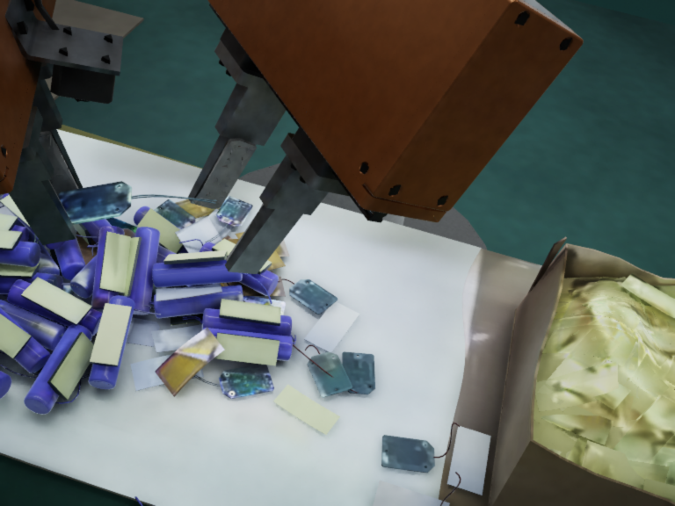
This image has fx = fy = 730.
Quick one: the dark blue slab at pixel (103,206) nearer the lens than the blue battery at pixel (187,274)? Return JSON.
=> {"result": true}
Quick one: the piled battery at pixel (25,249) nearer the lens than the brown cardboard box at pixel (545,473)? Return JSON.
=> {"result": false}
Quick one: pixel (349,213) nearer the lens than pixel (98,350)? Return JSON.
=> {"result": false}
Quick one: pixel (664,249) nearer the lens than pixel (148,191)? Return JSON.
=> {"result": false}
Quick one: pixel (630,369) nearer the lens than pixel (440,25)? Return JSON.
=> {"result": false}
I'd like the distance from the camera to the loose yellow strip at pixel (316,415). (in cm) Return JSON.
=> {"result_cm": 51.6}
